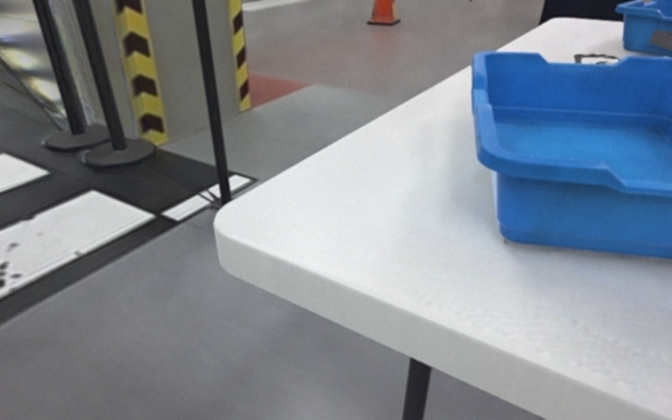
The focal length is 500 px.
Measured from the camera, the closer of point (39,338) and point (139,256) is point (39,338).
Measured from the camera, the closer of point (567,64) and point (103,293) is point (567,64).
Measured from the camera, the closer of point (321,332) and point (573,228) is point (573,228).
